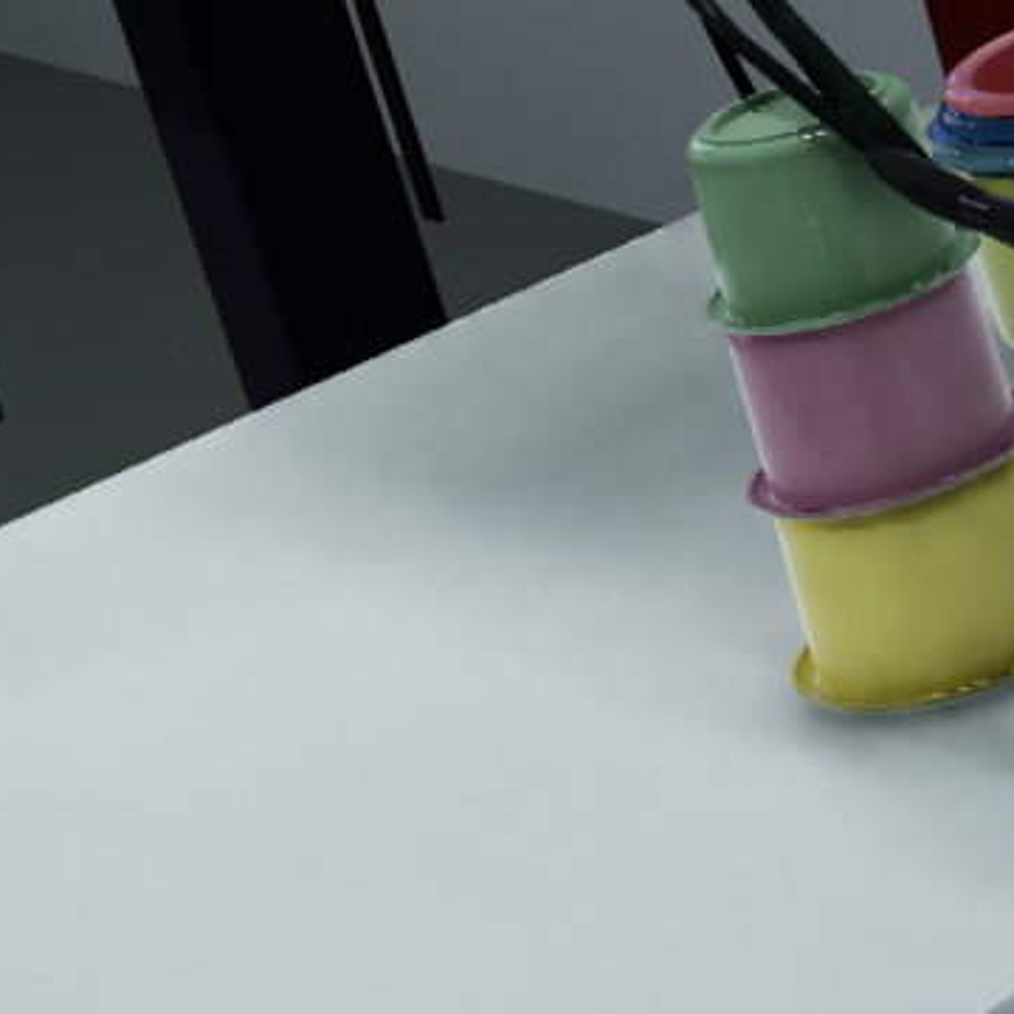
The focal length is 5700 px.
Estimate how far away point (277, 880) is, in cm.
111.7
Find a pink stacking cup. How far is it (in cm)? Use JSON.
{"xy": [854, 454], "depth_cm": 108.9}
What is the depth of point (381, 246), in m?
2.296
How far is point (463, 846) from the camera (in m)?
1.105
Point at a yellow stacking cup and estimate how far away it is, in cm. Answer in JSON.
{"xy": [990, 553], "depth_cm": 109.6}
